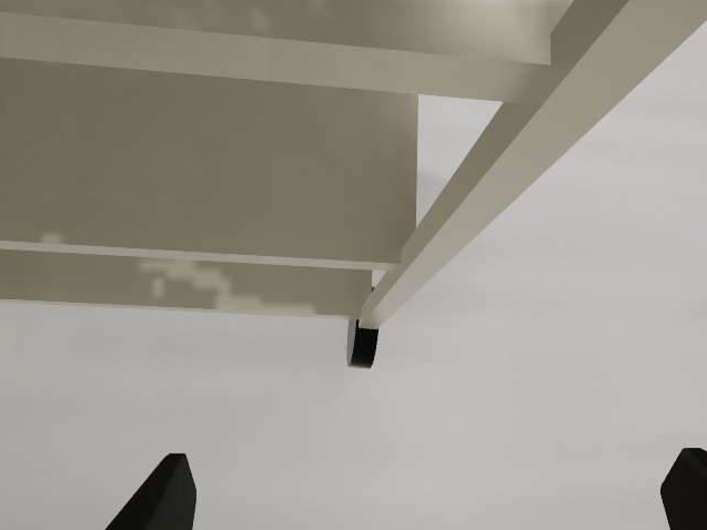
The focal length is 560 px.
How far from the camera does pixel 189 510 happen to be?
4.06 inches

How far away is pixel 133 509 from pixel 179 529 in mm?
15

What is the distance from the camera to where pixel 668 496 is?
0.337 ft

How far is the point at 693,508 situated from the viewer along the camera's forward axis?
95mm

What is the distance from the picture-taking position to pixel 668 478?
10.3 centimetres

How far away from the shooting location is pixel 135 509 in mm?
85

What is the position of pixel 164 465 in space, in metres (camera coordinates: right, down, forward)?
(-0.033, 0.035, 0.096)

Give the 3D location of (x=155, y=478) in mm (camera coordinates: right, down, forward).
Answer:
(-33, 36, 92)

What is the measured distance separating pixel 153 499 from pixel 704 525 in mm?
90

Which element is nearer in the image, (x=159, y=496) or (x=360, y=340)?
(x=159, y=496)

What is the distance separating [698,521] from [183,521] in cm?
8.9

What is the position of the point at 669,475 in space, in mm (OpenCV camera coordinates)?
(58, 39, 102)

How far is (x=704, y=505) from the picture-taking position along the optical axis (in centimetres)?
9.2

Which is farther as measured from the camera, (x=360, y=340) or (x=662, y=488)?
(x=360, y=340)

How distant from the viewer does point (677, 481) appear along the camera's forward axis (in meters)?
0.100

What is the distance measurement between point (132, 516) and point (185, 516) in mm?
19

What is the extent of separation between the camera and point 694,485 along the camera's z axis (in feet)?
0.312

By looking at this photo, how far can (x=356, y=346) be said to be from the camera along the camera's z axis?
0.728 m

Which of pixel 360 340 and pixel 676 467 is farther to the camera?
pixel 360 340

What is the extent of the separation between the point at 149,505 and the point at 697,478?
9.0 cm
